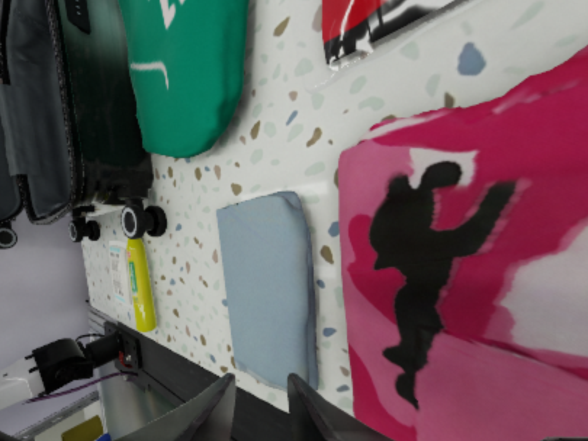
Say the depth of the blue grey folded cloth @ (247, 234). No need to be exact.
Approx. 24 centimeters
Say the depth of the point at (434, 260). No need to be exact.
Approx. 14 centimeters
Say the depth of the yellow bottle @ (143, 316). No need to be exact.
Approx. 35 centimeters
Say the depth of the point at (105, 282). No need to be exact.
Approx. 50 centimeters
Say the depth of the point at (206, 248). No need to be exact.
Approx. 30 centimeters
Say the depth of the green folded shirt @ (188, 51). No need to be exact.
Approx. 22 centimeters
The point at (469, 63) and the point at (523, 200): which of them is farther from the lens?
The point at (469, 63)
